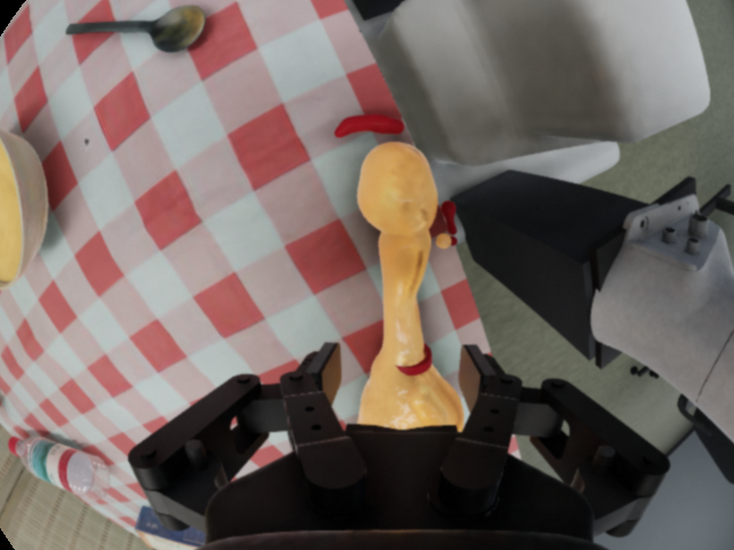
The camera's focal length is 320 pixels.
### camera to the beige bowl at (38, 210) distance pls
Estimated at 5.0 in.

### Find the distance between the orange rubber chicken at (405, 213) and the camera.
Looks like 6.3 in.

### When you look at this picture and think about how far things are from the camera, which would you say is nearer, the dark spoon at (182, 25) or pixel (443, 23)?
Should be the dark spoon at (182, 25).

